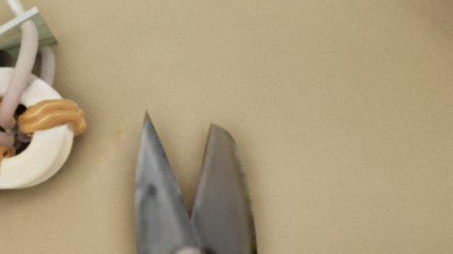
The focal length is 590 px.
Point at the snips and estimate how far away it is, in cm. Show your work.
Position in the image: (221, 249)
Edge pixels: (135, 237), (255, 225)
Size in the image = sqrt((255 - 135)^2 + (237 - 225)^2) = 121 px
True size ≈ 2.6 cm
Depth = focal length * true size / size in the image = 590 * 2.6 / 121 = 12.7 cm
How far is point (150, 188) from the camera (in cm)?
12.6
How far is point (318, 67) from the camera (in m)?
0.138
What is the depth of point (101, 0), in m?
0.141
